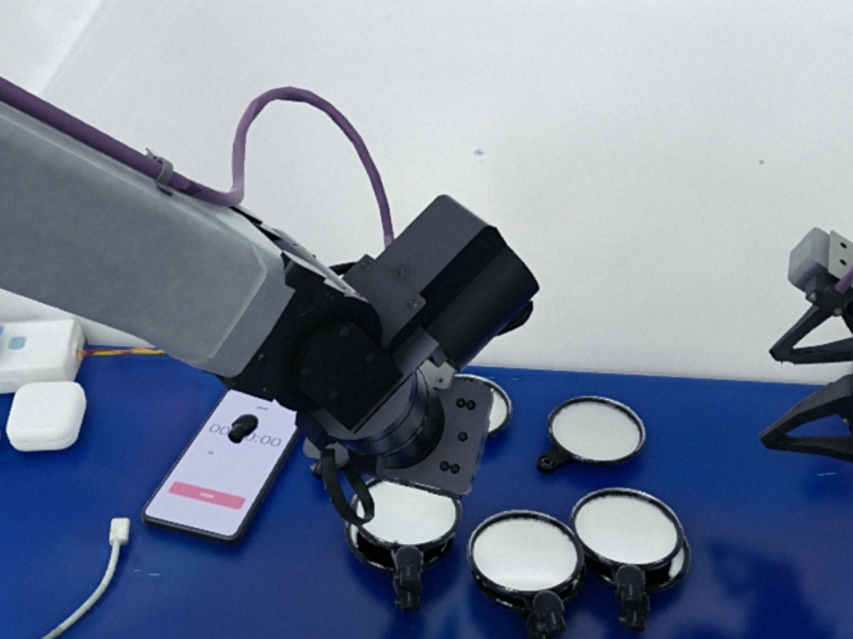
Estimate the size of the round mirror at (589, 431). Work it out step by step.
True size ≈ 8.0 cm
Edge pixels: (550, 437), (643, 425)
Apparent size = √((643 − 550)² + (437 − 425)²) = 94 px
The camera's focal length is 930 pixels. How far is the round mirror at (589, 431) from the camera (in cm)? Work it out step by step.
Depth = focal length × true size / apparent size = 930 × 8.0 / 94 = 79.1 cm
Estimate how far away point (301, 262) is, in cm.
35.9
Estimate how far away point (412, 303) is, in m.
0.425
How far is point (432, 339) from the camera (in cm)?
44.0
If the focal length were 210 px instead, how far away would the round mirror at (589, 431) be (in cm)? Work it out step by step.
Depth = focal length × true size / apparent size = 210 × 8.0 / 94 = 17.9 cm
